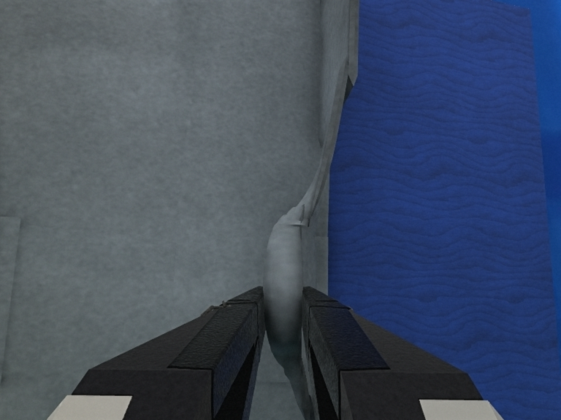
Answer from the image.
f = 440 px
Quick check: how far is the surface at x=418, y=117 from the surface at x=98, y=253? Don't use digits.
two hundred fifteen millimetres
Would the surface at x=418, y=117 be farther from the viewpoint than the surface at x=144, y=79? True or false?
true
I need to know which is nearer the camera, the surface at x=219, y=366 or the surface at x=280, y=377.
the surface at x=219, y=366
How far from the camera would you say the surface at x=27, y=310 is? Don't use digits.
two hundred thirteen millimetres
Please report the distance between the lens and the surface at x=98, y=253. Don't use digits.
two hundred twenty-six millimetres
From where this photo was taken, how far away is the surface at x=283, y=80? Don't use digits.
two hundred seventy millimetres
